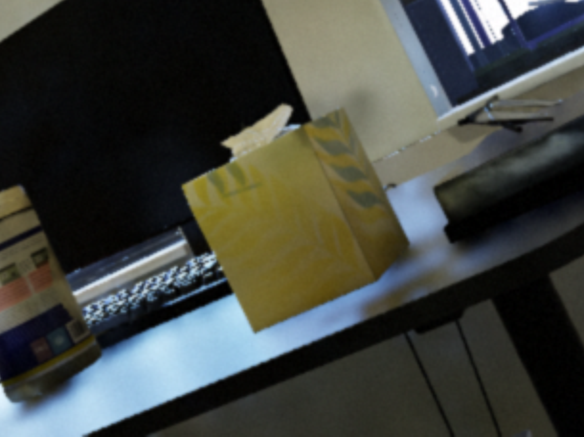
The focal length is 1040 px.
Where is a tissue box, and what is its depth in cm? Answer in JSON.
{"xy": [299, 188], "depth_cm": 77.8}
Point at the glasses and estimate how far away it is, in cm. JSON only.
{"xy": [516, 119], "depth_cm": 78.9}
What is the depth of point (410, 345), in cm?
157.1
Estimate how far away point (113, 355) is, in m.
1.104
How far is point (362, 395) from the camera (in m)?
1.650
